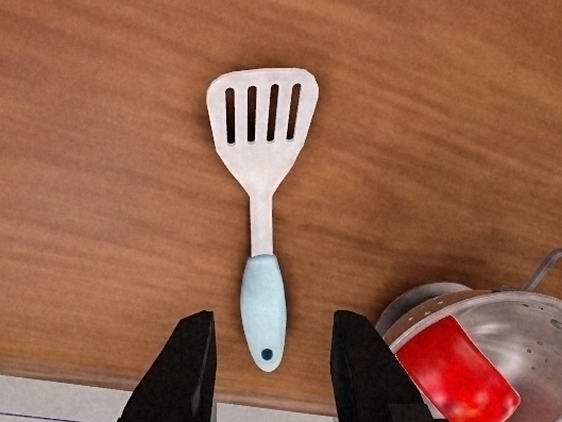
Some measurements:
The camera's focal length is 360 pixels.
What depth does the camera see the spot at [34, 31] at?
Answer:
4.3 inches.
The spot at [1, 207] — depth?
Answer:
5.0 inches.
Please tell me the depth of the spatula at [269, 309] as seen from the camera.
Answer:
5.8 inches.
